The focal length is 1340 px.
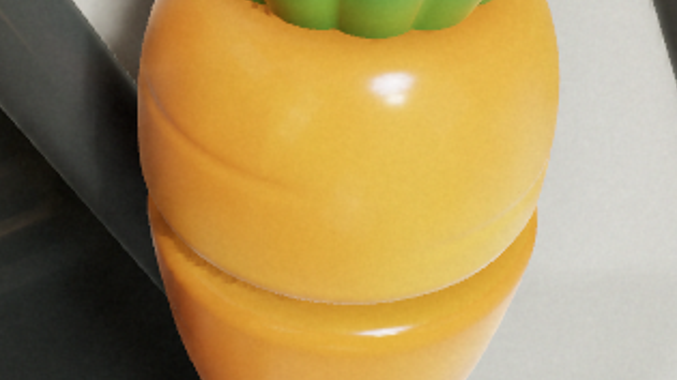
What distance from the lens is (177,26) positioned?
10.7 cm

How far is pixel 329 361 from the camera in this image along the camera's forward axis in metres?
0.118

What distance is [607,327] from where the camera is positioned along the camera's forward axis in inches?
7.29

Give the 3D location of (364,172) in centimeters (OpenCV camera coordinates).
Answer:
(0.2, -0.1, 10.3)

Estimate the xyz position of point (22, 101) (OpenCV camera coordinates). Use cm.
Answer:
(-3.1, -0.9, 13.2)

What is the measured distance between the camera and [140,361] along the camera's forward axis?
215 mm

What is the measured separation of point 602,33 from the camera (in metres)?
0.146

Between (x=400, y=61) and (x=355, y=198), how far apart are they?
0.037ft

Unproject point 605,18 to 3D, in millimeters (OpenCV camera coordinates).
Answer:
(28, -18, 144)

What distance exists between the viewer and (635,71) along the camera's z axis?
0.151 metres

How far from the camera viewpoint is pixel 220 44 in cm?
10.3

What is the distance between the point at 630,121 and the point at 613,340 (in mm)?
42

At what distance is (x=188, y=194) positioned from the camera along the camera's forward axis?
110 millimetres

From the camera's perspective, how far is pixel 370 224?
0.105m
